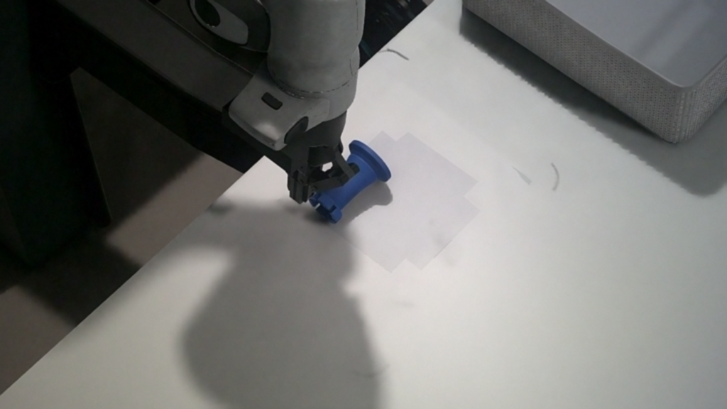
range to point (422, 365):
2.20 metres
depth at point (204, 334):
2.23 metres
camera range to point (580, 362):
2.19 metres
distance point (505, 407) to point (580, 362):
0.09 metres
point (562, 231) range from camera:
2.27 metres
